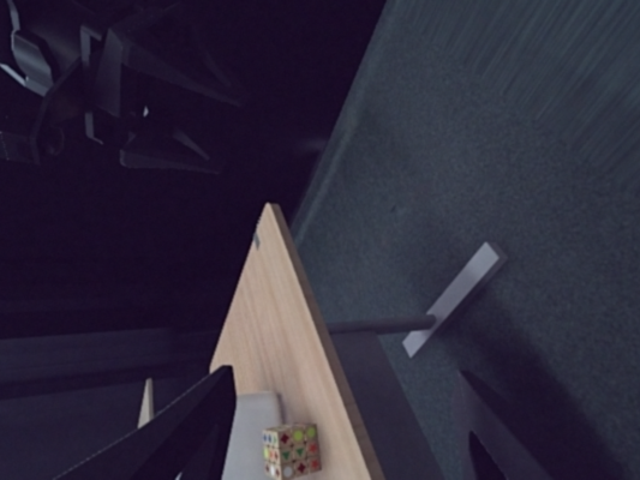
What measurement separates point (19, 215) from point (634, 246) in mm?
2020

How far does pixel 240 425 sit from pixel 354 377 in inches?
16.86

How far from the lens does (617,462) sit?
0.783 m

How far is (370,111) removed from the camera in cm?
161.5

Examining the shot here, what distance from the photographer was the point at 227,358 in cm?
93.2

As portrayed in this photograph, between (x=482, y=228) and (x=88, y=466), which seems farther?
(x=482, y=228)

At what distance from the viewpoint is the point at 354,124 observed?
1719 mm

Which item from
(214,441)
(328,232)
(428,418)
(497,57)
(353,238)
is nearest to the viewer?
(214,441)

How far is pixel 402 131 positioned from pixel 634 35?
73.1 centimetres

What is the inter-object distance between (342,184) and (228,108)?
57.6 cm

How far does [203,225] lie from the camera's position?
77.59 inches

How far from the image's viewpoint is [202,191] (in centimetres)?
180.4

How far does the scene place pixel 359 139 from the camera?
168.1 centimetres

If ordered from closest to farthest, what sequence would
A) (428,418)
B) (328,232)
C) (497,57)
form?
1. (497,57)
2. (428,418)
3. (328,232)

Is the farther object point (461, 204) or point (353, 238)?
point (353, 238)

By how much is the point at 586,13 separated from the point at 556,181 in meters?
0.376

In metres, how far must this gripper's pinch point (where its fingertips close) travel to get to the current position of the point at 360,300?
1.550

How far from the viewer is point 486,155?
109.4cm

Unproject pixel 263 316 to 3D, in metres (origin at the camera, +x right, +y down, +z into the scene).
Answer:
(-0.102, 0.139, 0.727)

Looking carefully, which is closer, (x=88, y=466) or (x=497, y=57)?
(x=88, y=466)

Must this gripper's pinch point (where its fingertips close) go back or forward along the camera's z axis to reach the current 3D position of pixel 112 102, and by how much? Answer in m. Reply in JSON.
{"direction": "forward", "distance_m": 0.180}

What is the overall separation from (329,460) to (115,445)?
1.626 feet

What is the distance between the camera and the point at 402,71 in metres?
1.437

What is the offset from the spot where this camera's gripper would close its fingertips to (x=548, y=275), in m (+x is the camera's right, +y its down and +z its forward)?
(0.540, 0.045, 0.817)

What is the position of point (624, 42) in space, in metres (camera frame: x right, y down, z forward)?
(0.633, -0.410, 0.794)

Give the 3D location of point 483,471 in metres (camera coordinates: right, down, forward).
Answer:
(0.037, 0.053, 0.089)

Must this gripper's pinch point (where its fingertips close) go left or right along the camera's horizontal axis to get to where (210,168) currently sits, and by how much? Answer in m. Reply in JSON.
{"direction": "left", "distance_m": 0.100}
